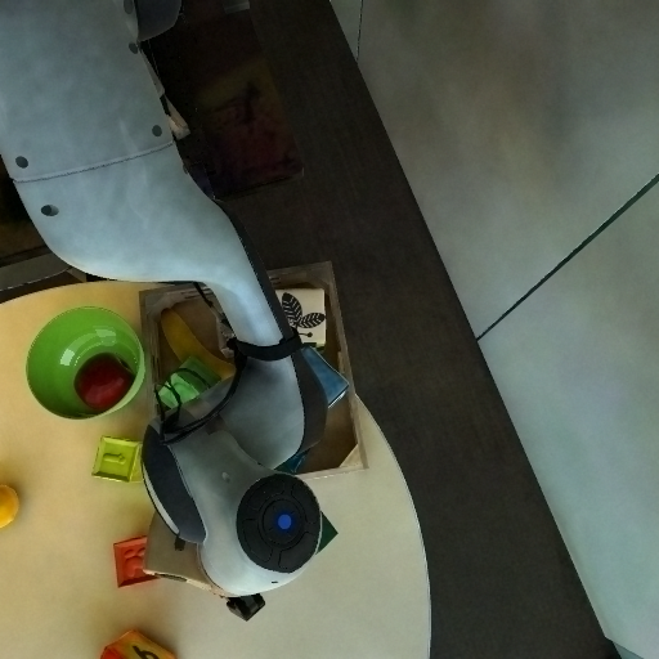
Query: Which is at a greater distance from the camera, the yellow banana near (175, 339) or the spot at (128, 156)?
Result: The yellow banana near (175, 339).
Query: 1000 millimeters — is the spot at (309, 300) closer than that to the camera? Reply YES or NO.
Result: YES.
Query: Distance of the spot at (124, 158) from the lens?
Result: 340 millimeters.
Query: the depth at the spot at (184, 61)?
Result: 994 millimeters.
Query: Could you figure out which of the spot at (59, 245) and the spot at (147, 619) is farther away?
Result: The spot at (147, 619).
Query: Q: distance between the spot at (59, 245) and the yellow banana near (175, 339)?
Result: 431 millimeters.
